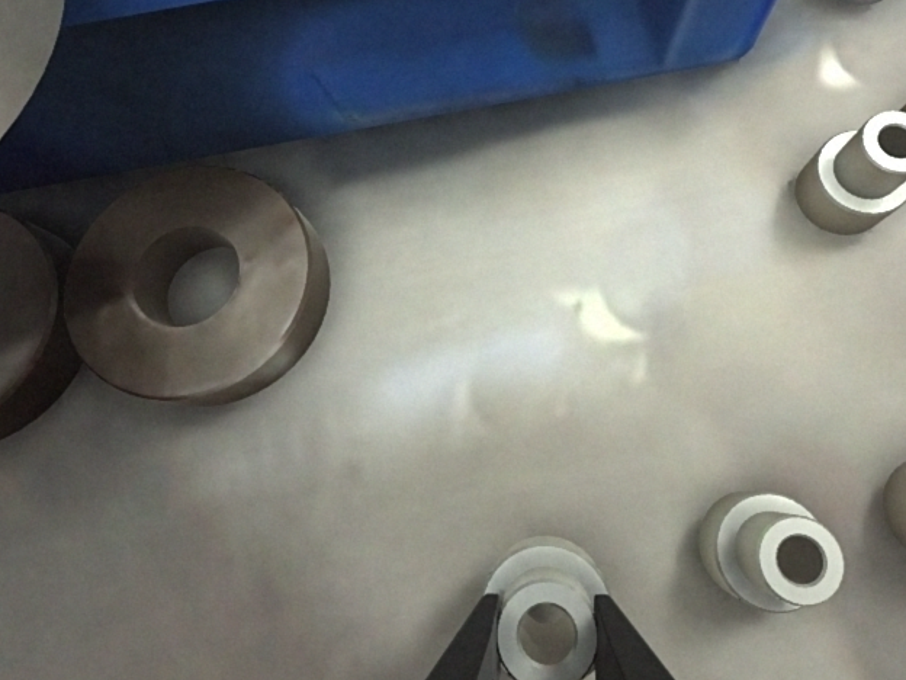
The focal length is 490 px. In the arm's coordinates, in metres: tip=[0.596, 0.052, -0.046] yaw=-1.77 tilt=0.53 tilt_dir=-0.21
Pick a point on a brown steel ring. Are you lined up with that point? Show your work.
Brown steel ring: at (132, 291)
Spot straight below the gripper: (543, 581)
Gap right in the picture ≈ -0.120 m
Gap up in the picture ≈ 0.082 m
Picture right, in the arm's axes = (cos(yaw), sin(yaw)) = (cos(-1.77), sin(-1.77)) = (-0.198, -0.980)
Picture up, in the arm's axes = (-sin(yaw), cos(yaw)) = (0.980, -0.198)
Move = gap right × picture right + gap up × picture up = -0.120 × (-0.198, -0.980) + 0.082 × (0.980, -0.198) = (0.104, 0.101) m
Goal = tip + move = (0.596, 0.052) + (0.104, 0.101) = (0.700, 0.153) m
Distance to move = √(0.104² + 0.101²) = 0.145 m
Lined up (within 0.02 m)? 0.145 ≥ 0.02, so no
